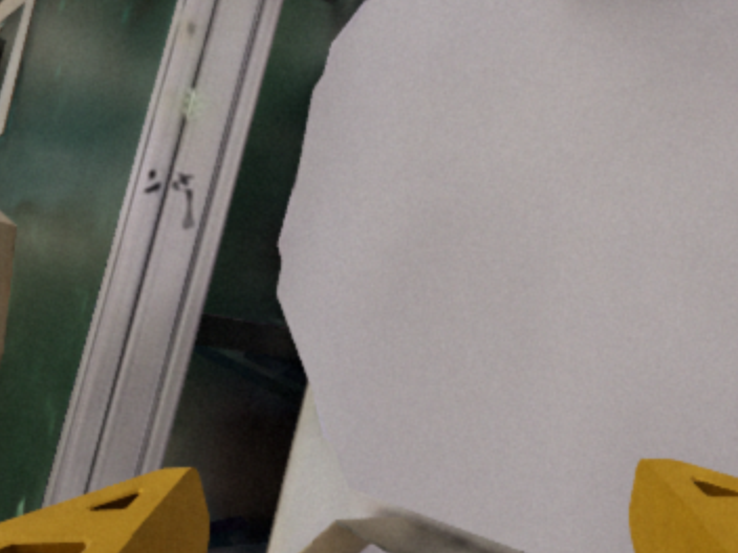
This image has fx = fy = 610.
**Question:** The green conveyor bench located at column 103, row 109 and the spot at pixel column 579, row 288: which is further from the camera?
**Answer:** the green conveyor bench located at column 103, row 109

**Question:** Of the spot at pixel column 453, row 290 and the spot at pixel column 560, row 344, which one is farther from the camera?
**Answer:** the spot at pixel column 453, row 290

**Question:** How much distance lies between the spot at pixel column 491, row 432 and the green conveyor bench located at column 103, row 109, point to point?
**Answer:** approximately 16.3 in

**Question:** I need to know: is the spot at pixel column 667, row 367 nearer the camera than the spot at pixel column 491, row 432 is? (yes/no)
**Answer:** yes

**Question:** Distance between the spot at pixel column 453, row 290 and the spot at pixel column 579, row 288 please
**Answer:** approximately 2.8 in

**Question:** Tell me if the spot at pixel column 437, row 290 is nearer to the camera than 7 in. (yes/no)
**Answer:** no

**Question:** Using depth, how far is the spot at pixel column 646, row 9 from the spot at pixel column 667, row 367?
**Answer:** approximately 6.0 in

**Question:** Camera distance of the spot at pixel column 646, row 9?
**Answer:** approximately 10.0 in

